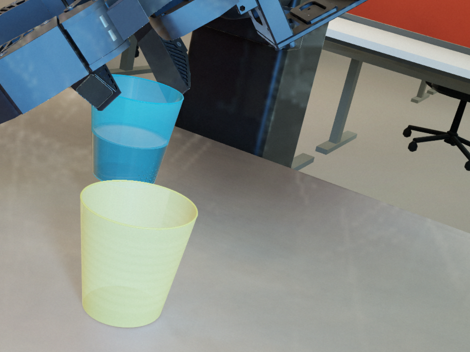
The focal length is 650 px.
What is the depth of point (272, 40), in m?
0.361
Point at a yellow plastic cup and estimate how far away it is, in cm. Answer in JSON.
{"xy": [123, 281], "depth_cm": 41.6}
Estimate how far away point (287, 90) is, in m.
0.961
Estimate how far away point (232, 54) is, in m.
0.924
